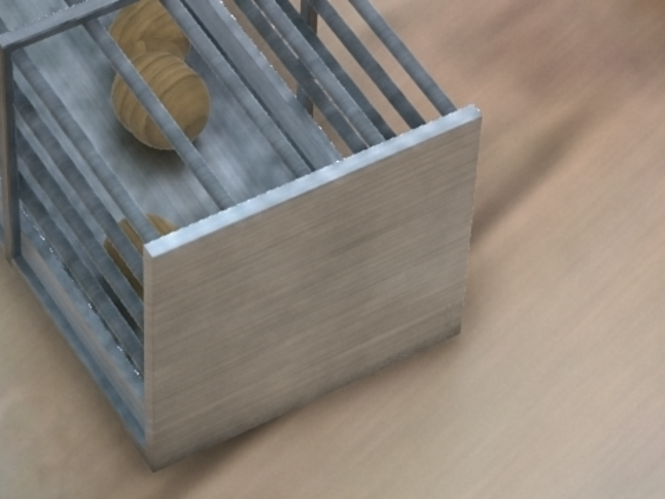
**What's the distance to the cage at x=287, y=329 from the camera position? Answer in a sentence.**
The depth is 557 mm.

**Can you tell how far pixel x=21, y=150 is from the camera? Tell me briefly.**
Maybe 568 mm.

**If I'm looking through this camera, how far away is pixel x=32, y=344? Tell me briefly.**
Depth: 582 mm.

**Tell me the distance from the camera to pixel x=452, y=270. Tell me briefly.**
Maybe 571 mm.

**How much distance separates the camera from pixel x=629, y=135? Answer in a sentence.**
It's roughly 616 mm from the lens.

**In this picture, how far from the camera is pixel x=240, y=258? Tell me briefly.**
Roughly 537 mm.

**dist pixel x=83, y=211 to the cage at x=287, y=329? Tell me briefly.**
Around 56 mm, point to point.

